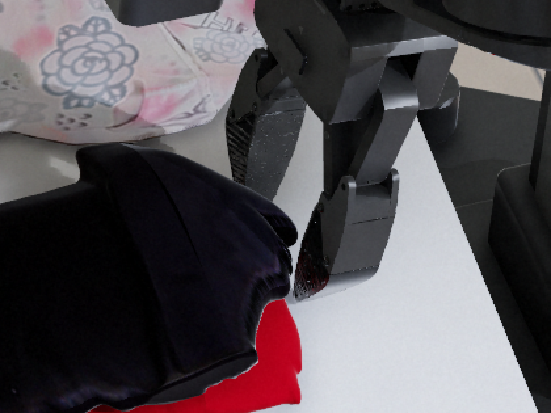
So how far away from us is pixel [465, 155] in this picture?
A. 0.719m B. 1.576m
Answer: B. 1.576m
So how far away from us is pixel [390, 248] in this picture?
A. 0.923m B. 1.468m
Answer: A. 0.923m
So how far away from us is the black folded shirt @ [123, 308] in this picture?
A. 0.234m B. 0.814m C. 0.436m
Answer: B. 0.814m
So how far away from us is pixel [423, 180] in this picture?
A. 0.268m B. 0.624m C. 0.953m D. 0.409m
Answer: C. 0.953m
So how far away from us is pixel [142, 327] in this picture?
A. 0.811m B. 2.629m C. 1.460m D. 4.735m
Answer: A. 0.811m
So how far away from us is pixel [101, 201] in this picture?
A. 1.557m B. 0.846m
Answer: B. 0.846m
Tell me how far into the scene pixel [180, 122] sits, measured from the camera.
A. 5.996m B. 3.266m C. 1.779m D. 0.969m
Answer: D. 0.969m
